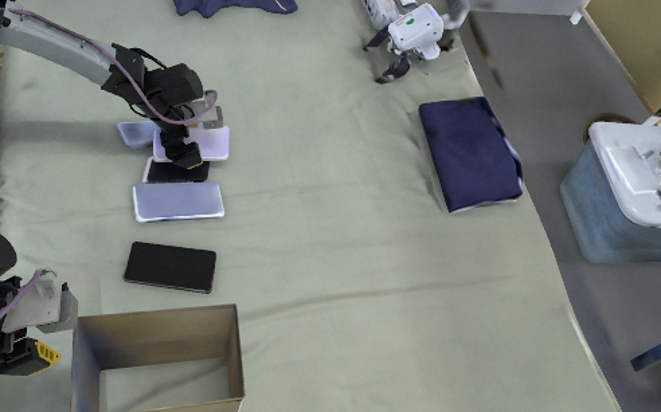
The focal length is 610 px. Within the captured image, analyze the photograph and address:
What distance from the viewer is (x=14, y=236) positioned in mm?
1208

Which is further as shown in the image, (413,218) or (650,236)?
(650,236)

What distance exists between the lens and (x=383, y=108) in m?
1.579

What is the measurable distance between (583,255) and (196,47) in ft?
4.530

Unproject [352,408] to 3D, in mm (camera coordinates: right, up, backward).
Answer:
(42, -381, -1137)

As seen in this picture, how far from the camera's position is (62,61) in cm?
107.8

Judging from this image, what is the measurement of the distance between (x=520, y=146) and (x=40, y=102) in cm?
158.0

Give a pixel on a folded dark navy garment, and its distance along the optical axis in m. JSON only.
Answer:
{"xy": [465, 167], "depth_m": 1.441}

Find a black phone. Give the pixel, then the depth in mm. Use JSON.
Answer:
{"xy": [190, 263], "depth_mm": 1232}

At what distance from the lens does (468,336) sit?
4.137 ft

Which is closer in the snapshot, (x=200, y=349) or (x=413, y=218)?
(x=200, y=349)

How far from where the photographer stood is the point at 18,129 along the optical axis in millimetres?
1343

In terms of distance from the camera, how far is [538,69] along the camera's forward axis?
2.489 metres

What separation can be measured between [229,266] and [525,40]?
1.874 meters

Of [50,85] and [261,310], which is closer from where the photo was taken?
[261,310]

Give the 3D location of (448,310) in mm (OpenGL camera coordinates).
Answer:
(251, -224, -1285)

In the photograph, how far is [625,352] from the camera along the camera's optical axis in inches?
72.26

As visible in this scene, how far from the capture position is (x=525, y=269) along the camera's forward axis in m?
1.377

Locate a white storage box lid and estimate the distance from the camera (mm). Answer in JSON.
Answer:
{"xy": [645, 180], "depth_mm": 1813}

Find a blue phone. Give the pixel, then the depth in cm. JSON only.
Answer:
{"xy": [157, 204], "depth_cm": 129.2}

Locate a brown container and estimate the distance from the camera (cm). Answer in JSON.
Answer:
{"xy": [156, 333], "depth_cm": 100.6}

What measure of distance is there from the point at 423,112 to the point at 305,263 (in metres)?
0.526
